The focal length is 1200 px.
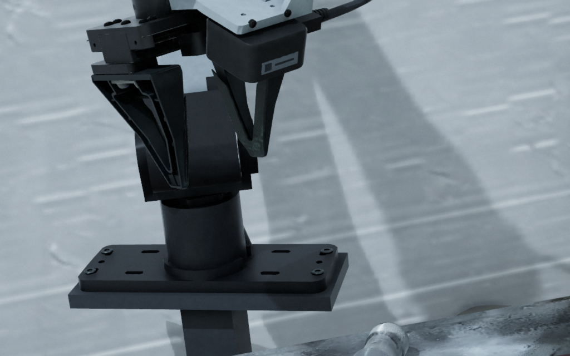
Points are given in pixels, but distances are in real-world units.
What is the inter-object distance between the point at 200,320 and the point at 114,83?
0.991 ft

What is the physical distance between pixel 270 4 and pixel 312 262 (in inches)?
12.92

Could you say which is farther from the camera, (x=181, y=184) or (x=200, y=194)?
(x=200, y=194)

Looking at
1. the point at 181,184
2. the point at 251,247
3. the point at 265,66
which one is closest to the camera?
the point at 265,66

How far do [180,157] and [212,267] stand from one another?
238mm

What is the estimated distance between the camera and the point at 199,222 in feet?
2.963

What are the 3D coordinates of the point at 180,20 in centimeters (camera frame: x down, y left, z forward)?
(-8.8, 5.8, 66.5)

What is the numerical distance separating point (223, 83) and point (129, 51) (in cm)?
9.5

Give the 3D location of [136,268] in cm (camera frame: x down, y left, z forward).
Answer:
(7.2, 11.8, 94.9)

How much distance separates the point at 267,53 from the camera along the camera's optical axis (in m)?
0.624

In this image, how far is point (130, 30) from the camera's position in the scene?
0.660m

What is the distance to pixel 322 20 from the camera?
668 mm

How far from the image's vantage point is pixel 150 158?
2.829 feet

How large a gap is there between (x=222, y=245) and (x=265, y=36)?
31.7cm

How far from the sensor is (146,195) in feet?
2.964

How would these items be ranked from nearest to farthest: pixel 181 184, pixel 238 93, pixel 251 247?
pixel 181 184 → pixel 238 93 → pixel 251 247

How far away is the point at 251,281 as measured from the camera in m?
0.907

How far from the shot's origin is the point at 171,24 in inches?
26.06

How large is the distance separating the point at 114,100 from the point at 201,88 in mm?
173

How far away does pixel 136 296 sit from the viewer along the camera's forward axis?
92.7 cm

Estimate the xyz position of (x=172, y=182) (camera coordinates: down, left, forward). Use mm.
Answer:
(3, 67, 714)

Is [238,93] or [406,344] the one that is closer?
[238,93]

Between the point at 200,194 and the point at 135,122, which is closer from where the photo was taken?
the point at 135,122
